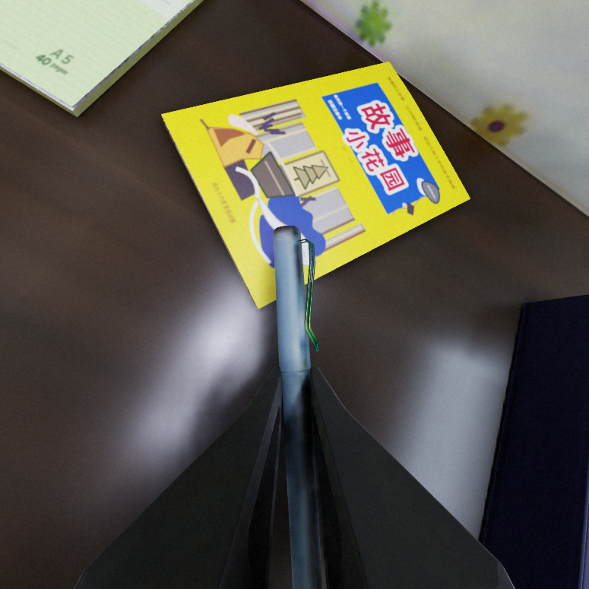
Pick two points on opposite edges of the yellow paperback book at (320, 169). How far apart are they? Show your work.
Real size ~ 14.4 cm
Endpoints: (279, 87), (363, 253)
Size in the image = sqrt((363 - 279)**2 + (253 - 87)**2) = 186 px
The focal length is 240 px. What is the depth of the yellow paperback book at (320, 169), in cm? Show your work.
Depth = focal length * real size / size in the image = 240 * 14.4 / 186 = 18.6 cm
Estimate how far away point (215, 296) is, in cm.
15.8
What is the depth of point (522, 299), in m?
0.217
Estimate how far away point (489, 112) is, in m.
0.227
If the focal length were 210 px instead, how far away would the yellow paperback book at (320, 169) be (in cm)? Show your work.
Depth = focal length * real size / size in the image = 210 * 14.4 / 186 = 16.3 cm
